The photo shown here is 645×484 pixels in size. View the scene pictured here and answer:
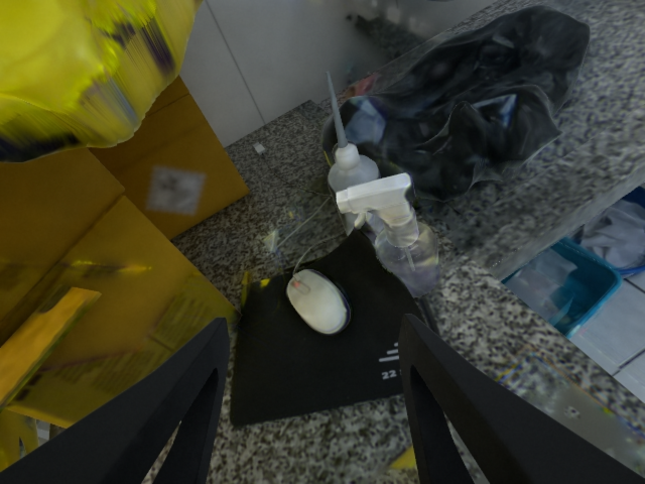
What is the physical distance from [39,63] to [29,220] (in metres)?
0.162

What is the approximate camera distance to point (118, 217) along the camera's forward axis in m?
0.294

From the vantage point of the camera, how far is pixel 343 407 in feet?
1.108

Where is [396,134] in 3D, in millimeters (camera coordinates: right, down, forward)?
(92, -133, 456)

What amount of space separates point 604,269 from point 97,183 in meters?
1.063

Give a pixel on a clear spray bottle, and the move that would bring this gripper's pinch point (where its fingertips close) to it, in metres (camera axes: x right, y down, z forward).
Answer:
[420,271], offset (0.097, 0.001, 0.238)

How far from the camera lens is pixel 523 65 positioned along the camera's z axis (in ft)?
1.598

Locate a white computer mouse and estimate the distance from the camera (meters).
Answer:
(331,314), 0.377 meters

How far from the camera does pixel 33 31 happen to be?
13.0 centimetres

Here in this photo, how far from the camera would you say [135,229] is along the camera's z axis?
308 millimetres

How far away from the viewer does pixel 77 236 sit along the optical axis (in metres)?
0.274

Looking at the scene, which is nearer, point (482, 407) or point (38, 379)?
point (482, 407)

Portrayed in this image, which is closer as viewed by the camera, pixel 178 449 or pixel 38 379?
pixel 178 449

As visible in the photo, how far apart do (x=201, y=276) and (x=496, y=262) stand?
308 mm

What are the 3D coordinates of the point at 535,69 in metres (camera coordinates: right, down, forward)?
(0.279, -0.226, 0.480)

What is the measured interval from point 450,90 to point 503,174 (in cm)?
15.4

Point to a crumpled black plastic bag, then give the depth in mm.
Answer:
(431, 122), 462 mm

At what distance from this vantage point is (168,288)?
0.346 m

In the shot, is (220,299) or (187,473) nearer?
(187,473)

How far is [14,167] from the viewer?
9.28 inches
